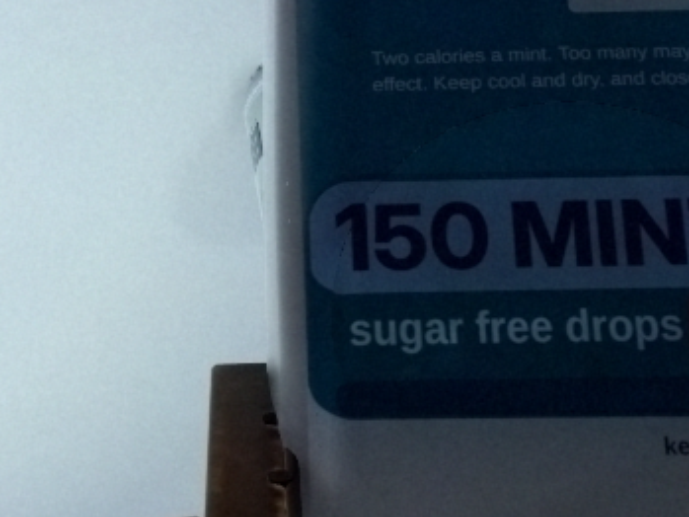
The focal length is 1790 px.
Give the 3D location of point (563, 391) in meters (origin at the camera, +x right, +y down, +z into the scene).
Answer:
(0.017, 0.010, 0.143)

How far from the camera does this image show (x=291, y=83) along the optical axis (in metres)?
0.15

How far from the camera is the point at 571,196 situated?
0.15 meters

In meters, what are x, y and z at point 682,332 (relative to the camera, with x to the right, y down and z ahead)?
(0.026, 0.006, 0.145)

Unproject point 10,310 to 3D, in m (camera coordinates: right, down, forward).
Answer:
(-0.122, 0.019, 0.646)

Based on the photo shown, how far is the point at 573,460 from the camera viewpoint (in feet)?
0.46

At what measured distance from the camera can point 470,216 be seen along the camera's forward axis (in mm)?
148

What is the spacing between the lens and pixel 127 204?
606mm

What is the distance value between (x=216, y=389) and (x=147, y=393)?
55.8cm

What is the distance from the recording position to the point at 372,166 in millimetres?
149

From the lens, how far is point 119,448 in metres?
0.74

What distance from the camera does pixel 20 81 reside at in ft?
1.79

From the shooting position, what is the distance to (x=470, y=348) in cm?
14.4
